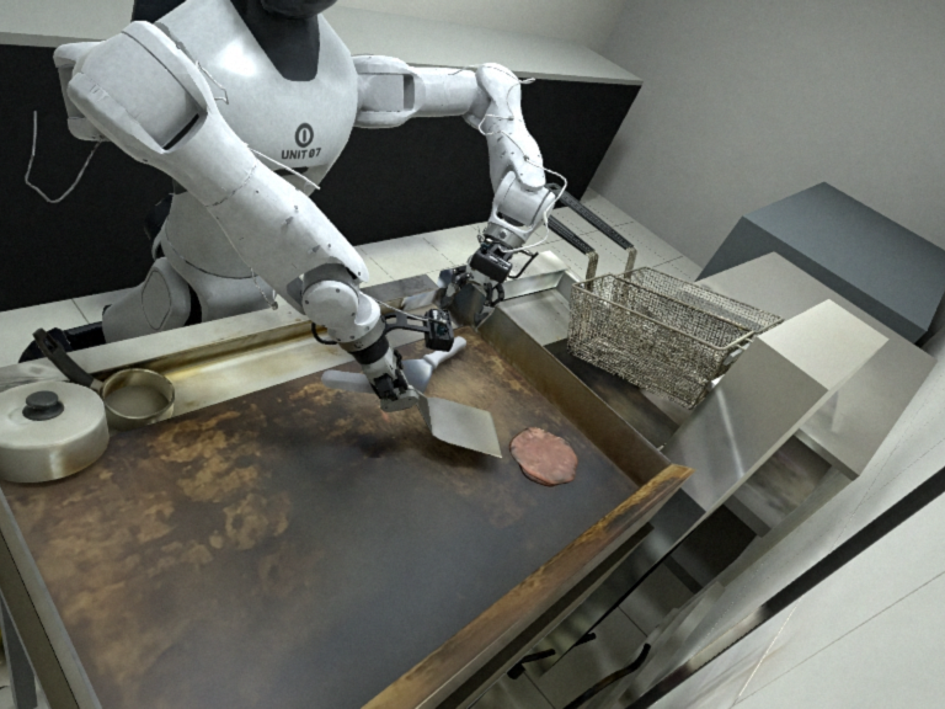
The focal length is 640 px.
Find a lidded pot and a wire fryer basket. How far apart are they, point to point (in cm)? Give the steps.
Lidded pot: pixel (7, 432), depth ~ 79.1 cm
Wire fryer basket: pixel (570, 239), depth ~ 138.3 cm
Difference across the image ~ 90.1 cm
Depth difference = 138.3 - 79.1 = 59.2 cm
Straight-line distance = sqrt(difference across the image**2 + depth difference**2) = sqrt(90.1**2 + 59.2**2) = 107.8 cm
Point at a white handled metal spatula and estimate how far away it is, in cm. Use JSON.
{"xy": [471, 424], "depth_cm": 109.7}
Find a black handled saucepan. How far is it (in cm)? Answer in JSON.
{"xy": [122, 377], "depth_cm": 97.8}
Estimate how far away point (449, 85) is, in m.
1.254
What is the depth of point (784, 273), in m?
2.406
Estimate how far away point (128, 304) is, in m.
1.427
